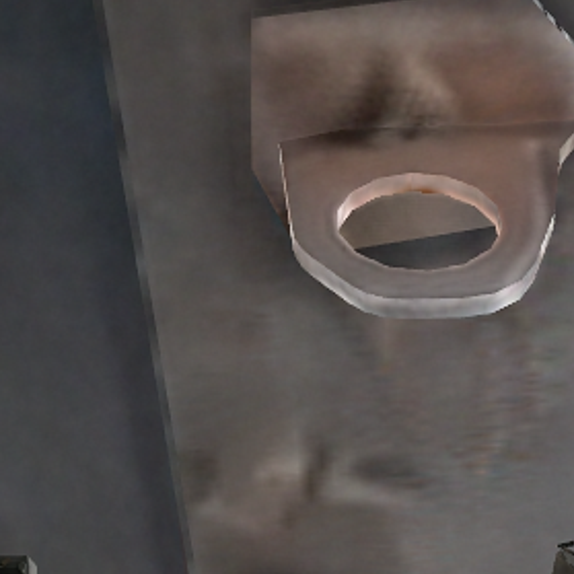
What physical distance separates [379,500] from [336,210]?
4.4 cm

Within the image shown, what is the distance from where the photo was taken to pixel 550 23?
0.071 meters

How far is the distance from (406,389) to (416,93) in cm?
3.0

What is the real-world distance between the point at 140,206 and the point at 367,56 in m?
0.021

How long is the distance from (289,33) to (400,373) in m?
0.034

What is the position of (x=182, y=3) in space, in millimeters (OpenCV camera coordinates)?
(-7, -19, 72)

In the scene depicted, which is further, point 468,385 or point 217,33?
point 468,385

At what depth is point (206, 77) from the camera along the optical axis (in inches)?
2.97

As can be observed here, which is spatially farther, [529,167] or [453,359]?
[453,359]

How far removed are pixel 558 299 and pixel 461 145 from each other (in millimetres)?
21

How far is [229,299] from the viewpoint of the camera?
0.290 feet

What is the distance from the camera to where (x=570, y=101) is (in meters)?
0.075

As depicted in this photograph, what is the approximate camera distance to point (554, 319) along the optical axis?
0.090m

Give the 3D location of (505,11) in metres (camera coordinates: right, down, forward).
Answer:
(0.014, -0.018, 0.071)

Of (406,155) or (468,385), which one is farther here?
(468,385)

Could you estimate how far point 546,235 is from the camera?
2.63 inches

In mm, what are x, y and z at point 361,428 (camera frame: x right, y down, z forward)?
(7, 13, 98)

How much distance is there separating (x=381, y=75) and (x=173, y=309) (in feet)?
0.089

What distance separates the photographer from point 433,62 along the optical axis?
0.240ft

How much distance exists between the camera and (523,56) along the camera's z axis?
2.87 inches

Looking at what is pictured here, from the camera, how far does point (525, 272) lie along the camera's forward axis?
64 millimetres
